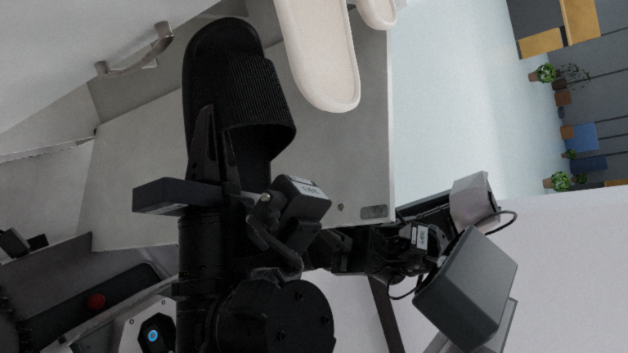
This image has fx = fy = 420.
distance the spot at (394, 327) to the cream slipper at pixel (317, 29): 1.97m
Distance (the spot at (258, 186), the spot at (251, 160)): 0.03m
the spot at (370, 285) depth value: 2.07m
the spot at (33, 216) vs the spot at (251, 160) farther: the spot at (33, 216)
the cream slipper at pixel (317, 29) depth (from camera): 0.34m
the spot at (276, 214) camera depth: 0.26m
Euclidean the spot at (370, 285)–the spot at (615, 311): 0.98m
